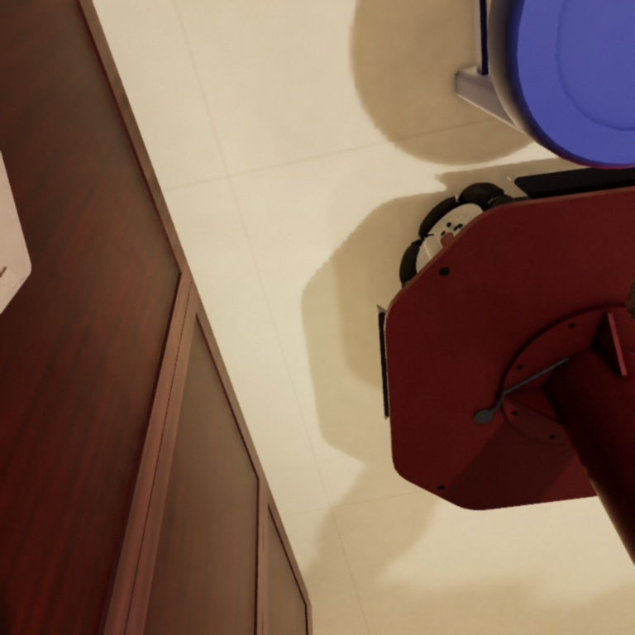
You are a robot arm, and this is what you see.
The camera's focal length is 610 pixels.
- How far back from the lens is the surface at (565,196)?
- About 688 mm
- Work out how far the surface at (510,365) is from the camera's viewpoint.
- About 818 mm
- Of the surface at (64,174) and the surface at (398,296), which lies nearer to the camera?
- The surface at (64,174)
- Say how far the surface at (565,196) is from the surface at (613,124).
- About 112 mm
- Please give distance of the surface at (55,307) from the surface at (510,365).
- About 573 mm
